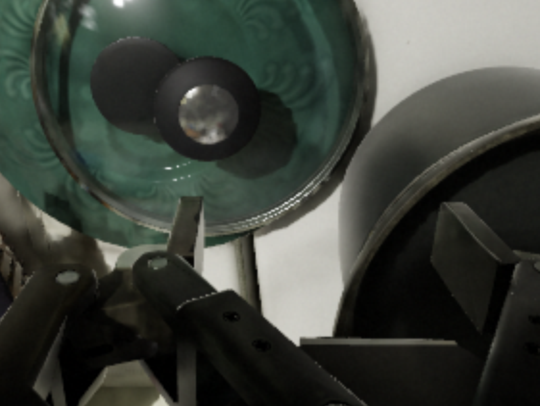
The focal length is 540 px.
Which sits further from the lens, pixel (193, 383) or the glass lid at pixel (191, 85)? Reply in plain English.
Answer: When the glass lid at pixel (191, 85) and pixel (193, 383) are compared by camera distance, the farther is the glass lid at pixel (191, 85).
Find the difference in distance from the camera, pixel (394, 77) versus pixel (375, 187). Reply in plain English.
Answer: The additional distance from the camera to pixel (394, 77), beyond pixel (375, 187), is 6.9 cm.
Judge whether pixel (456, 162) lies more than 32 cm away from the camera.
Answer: No.
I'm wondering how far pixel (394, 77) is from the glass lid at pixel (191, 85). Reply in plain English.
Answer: Measured in 3D, the distance from the glass lid at pixel (191, 85) to pixel (394, 77) is 14.0 cm.
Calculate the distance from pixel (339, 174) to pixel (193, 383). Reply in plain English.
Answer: The straight-line distance between pixel (339, 174) and pixel (193, 383) is 27.3 cm.
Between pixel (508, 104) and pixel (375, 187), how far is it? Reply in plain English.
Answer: The Euclidean distance from pixel (375, 187) to pixel (508, 104) measures 6.8 cm.
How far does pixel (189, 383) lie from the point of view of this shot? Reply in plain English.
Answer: The distance from the camera to pixel (189, 383) comes out to 10.0 cm.
